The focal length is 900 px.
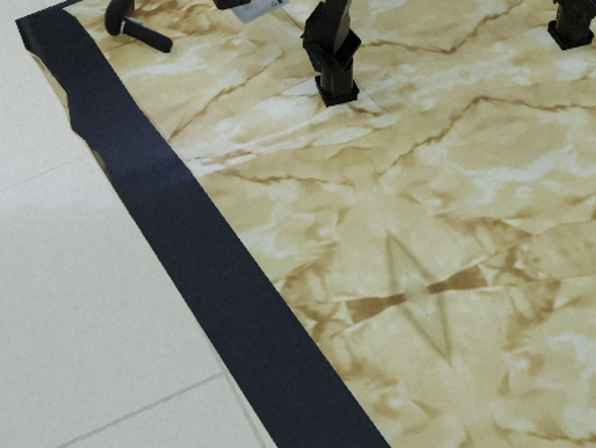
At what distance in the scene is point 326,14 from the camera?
1456 millimetres

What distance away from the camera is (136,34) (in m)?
1.695

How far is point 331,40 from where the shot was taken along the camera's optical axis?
1473 millimetres

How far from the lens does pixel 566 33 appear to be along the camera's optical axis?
5.380ft

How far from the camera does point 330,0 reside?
143.1 cm

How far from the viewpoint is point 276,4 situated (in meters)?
1.594

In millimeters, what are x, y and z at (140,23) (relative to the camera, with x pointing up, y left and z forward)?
(387, 302, 1719)

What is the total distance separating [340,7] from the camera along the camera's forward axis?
1.433 metres

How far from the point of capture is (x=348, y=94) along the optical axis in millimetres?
1576

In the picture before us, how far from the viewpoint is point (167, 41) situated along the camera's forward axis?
1683 mm
